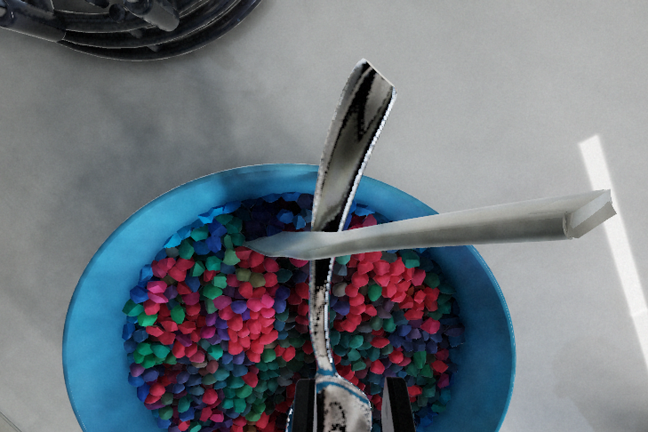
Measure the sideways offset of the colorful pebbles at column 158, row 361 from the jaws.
8.4 cm left.

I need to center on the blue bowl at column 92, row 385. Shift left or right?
Left, I think.

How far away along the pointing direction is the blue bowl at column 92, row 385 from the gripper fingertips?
1.8 cm ahead.

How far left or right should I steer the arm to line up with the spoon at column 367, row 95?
0.3 cm right, approximately.

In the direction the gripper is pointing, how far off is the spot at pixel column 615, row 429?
5.9 cm ahead.

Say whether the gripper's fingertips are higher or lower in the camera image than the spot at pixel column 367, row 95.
The gripper's fingertips are lower in the camera image.

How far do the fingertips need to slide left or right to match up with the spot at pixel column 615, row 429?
For the spot at pixel column 615, row 429: 18.0 cm right.

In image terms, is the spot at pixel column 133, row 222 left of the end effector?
yes

